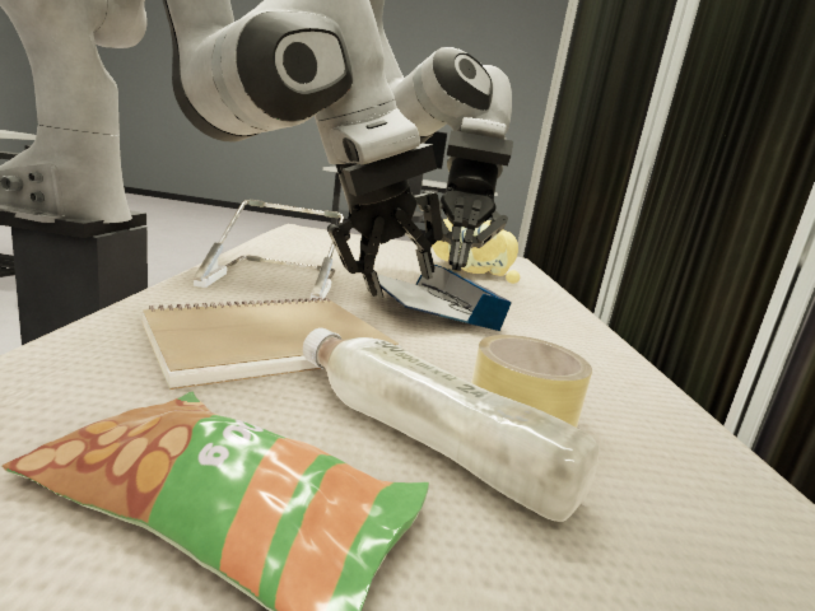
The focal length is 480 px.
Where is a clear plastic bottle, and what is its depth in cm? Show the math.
Pixel: (456, 421)
Edge pixels: (436, 450), (473, 384)
Apparent size = sqrt((473 - 436)^2 + (450 - 384)^2) = 76 px
Actual size ≈ 5.0 cm
Distance = focal length * actual size / apparent size = 480 * 5.0 / 76 = 31.6 cm
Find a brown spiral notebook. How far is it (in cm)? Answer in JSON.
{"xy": [213, 341], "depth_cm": 41.8}
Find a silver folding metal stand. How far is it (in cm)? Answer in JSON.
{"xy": [213, 271], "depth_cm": 62.5}
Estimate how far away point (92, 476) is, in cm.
23.7
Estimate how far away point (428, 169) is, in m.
0.494
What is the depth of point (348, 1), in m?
0.449
